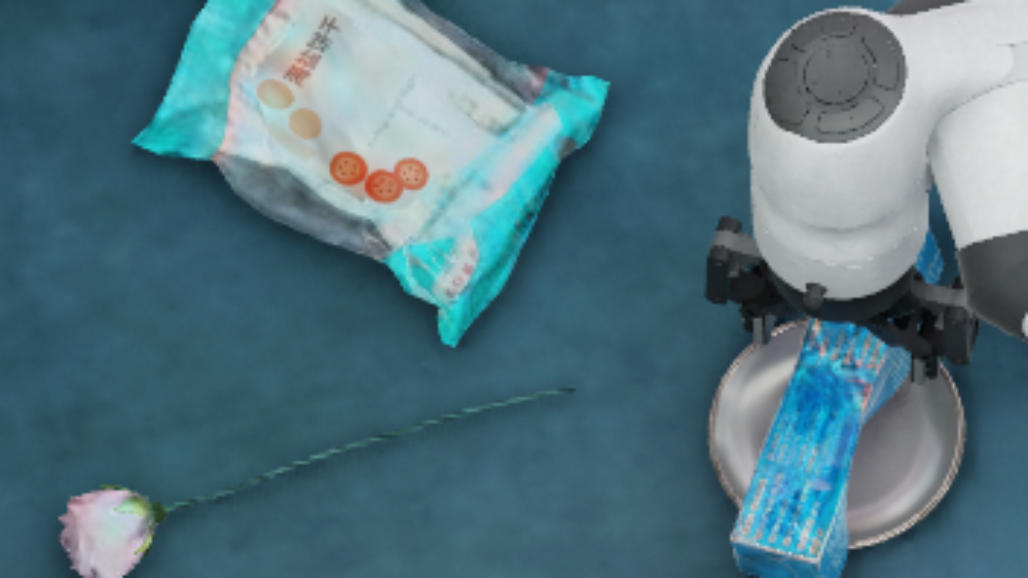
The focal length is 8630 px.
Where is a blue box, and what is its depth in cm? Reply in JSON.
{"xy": [822, 398], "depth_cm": 452.8}
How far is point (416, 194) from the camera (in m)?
4.59
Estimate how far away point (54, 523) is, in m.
4.57
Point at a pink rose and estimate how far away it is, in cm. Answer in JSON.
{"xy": [100, 523], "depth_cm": 451.4}
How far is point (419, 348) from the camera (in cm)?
460.3
